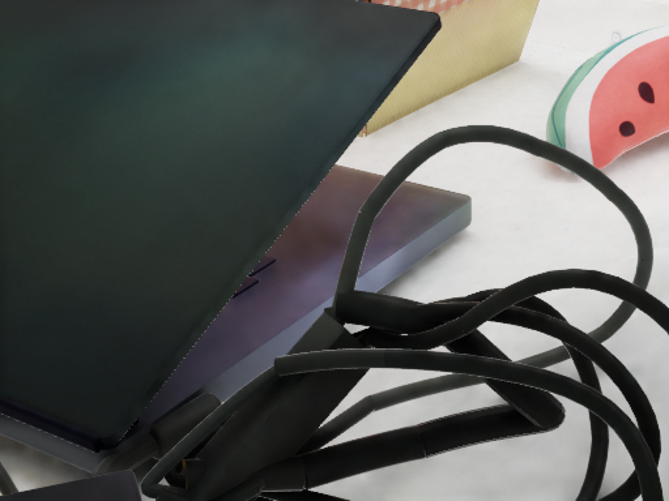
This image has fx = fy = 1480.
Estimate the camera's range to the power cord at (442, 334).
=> 45.5 cm
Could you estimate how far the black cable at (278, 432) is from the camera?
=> 45.8 cm
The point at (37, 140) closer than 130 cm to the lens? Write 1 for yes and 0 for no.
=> 1
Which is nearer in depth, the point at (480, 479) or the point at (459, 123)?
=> the point at (480, 479)
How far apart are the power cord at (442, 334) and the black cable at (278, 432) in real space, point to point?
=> 5.9 cm
